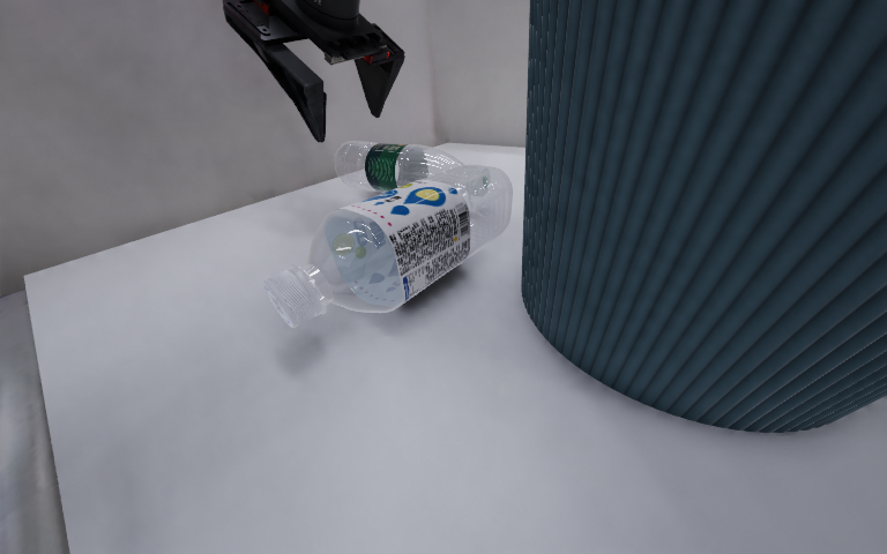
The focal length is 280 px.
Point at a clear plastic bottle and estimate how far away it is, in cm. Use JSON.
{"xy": [350, 260], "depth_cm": 14.7}
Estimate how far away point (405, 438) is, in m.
0.120
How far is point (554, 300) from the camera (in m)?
0.138
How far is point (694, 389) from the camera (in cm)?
10.7
